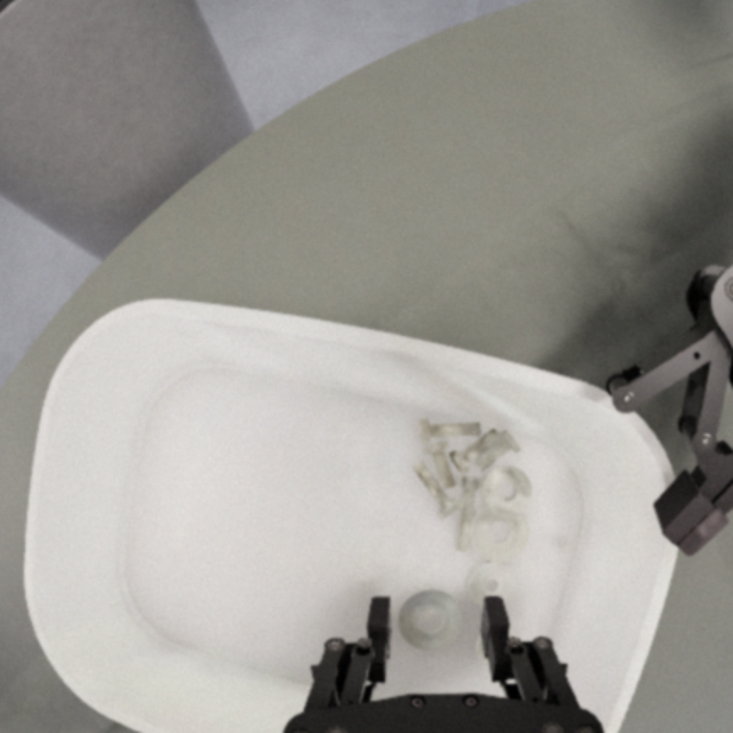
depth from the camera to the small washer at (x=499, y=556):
7 inches.
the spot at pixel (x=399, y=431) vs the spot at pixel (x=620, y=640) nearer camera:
The spot at pixel (x=620, y=640).
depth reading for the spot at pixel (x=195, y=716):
5 inches.
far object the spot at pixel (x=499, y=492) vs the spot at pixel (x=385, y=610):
The spot at pixel (x=499, y=492).
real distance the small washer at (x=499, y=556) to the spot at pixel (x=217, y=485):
5 inches.
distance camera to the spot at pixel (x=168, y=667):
6 inches.
